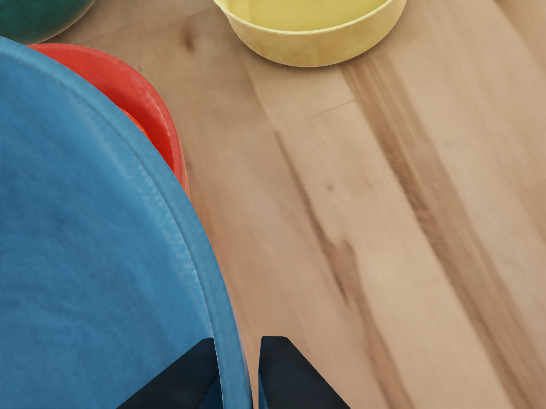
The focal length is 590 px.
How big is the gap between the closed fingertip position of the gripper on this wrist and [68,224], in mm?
65

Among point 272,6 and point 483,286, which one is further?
point 272,6

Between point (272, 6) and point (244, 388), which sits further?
point (272, 6)

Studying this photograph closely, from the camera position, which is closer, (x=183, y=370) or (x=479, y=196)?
(x=183, y=370)

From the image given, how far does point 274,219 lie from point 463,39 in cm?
14.3

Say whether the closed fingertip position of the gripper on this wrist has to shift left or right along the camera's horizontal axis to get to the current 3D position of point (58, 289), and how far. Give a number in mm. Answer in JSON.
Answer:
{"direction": "left", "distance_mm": 47}

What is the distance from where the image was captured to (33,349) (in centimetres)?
14.6

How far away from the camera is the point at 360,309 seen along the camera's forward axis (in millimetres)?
272

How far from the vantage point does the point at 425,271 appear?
0.274m

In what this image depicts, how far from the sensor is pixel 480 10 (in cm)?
32.6

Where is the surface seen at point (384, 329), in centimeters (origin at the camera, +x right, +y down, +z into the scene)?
(5.0, 5.6, 26.7)

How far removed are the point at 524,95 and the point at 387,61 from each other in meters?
0.073

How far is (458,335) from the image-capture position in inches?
10.27

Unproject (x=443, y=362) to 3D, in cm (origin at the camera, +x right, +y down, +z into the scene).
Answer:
(7.4, 6.9, 25.7)

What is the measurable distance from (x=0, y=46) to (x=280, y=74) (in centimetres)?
24.5

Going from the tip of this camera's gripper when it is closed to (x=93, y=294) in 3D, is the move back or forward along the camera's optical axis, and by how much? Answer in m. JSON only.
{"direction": "forward", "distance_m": 0.048}

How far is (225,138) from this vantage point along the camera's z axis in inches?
12.56

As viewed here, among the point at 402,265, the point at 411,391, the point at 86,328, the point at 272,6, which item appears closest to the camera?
the point at 86,328

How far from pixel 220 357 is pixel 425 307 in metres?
0.213

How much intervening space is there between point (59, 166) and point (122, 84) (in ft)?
0.505

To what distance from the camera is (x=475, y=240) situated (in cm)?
27.6

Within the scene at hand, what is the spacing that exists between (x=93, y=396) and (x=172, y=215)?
80 mm

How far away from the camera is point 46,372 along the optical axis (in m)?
0.144

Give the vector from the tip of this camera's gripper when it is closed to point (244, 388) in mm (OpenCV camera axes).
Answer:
(2, -5, -25)

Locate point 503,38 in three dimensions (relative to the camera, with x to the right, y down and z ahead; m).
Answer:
(0.123, -0.089, 0.317)

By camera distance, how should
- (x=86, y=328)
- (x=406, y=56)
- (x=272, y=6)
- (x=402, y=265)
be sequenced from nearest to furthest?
(x=86, y=328) < (x=402, y=265) < (x=406, y=56) < (x=272, y=6)

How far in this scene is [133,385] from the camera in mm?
136
